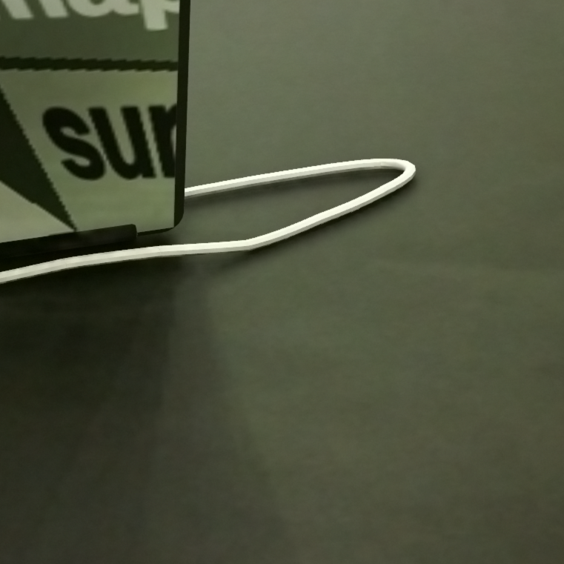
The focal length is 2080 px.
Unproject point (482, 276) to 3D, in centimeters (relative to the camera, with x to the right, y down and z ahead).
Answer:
(7.5, -0.2, 78.6)

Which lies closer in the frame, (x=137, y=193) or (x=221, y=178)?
(x=137, y=193)

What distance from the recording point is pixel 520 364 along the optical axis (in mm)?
725

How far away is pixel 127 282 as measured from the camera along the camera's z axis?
0.791m

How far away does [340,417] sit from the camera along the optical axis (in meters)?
0.696

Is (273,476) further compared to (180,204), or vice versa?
(180,204)

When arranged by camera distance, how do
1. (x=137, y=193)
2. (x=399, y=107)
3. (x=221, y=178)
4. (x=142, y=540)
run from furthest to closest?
1. (x=399, y=107)
2. (x=221, y=178)
3. (x=137, y=193)
4. (x=142, y=540)

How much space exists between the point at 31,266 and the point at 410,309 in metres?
0.145

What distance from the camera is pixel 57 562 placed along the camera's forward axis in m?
0.625

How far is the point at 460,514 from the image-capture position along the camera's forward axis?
0.642 metres

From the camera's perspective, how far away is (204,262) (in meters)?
0.804

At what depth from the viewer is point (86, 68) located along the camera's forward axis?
0.760 meters

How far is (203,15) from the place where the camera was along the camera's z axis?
1056 millimetres

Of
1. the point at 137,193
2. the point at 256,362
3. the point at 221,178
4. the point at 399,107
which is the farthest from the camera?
the point at 399,107

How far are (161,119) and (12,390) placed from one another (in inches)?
5.04

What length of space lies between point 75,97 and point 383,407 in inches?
6.67

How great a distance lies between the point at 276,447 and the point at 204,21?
0.414 m

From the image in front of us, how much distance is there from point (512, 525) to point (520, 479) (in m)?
0.027

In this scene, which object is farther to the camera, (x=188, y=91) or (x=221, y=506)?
(x=188, y=91)

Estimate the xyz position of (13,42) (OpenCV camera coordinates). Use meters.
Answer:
(-0.096, -0.086, 0.743)

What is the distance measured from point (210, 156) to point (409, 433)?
245 millimetres

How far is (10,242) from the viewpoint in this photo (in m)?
0.808

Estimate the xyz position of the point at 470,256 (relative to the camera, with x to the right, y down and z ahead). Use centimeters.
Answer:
(7.2, -1.0, 80.1)
